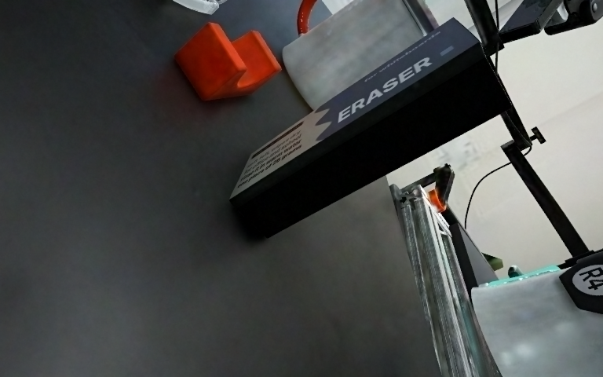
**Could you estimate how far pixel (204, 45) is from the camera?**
About 0.207 m from the camera.

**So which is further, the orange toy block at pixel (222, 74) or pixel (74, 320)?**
The orange toy block at pixel (222, 74) is further.

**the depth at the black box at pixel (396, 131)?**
It's 0.160 m away.

